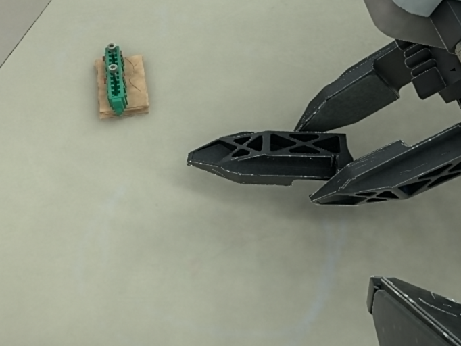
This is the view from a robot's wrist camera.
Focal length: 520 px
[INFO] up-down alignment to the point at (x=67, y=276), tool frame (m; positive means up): -0.116
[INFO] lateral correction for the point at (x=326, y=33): right
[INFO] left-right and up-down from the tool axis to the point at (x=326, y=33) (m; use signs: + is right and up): [0.085, -0.022]
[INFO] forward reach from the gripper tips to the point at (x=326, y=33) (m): 0.296
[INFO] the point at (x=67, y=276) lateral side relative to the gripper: left
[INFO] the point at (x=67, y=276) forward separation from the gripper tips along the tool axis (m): 0.153
